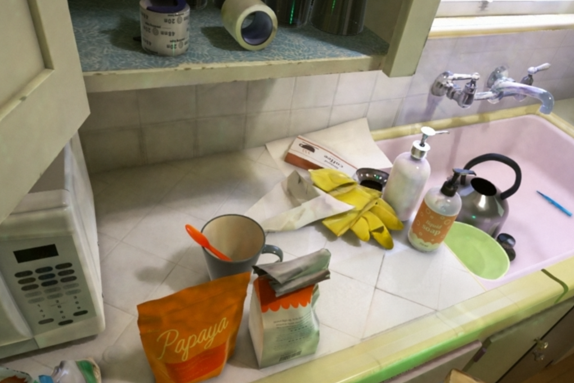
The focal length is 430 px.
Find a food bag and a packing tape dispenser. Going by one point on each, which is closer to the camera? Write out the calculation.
Food bag: at (291, 319), depth ≈ 55.3 cm
Packing tape dispenser: at (155, 13), depth ≈ 45.9 cm
Compare the depths: 45.9 < 55.3
Closer to the camera: packing tape dispenser
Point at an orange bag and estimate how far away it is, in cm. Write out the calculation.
Position in the image: (190, 334)
Opposite edges: (145, 352), (241, 320)
Span in the image = √((241 - 145)² + (352 - 320)²) = 101 px
Real span ≈ 12.3 cm
Distance from the camera = focal length × real span / span in the image = 430 × 12.3 / 101 = 52.4 cm
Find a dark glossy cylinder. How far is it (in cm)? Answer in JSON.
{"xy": [334, 2], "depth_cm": 60.0}
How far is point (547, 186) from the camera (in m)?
1.370
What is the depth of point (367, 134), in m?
1.088
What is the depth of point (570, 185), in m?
1.323
